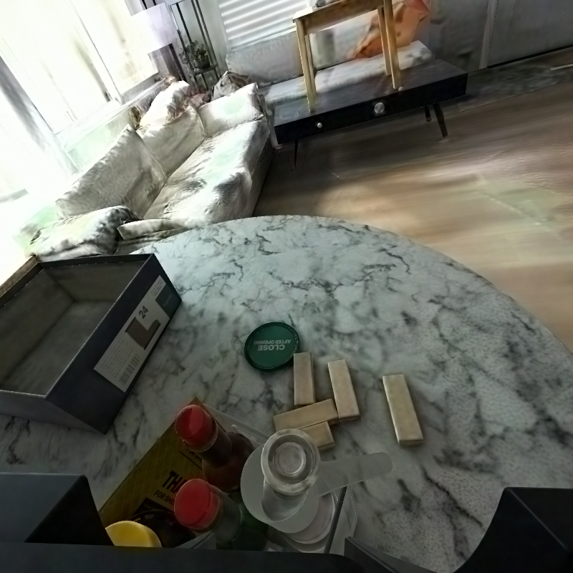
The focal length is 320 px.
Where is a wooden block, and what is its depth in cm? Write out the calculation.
Pixel: (317, 412)
Opposite edges: (275, 428), (336, 409)
Apparent size = √((336 − 275)² + (428 − 409)²) = 64 px
Real size ≈ 7.5 cm
Depth = focal length × real size / apparent size = 320 × 7.5 / 64 = 37.5 cm
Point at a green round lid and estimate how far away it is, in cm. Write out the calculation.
Pixel: (268, 345)
Opposite edges: (244, 347), (299, 347)
Apparent size = 299 − 244 = 55 px
Real size ≈ 8.7 cm
Depth = focal length × real size / apparent size = 320 × 8.7 / 55 = 50.6 cm
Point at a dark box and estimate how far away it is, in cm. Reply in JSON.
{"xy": [73, 316], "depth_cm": 68.2}
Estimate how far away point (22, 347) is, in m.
0.626
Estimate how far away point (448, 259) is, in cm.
50.4
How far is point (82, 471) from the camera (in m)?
0.423
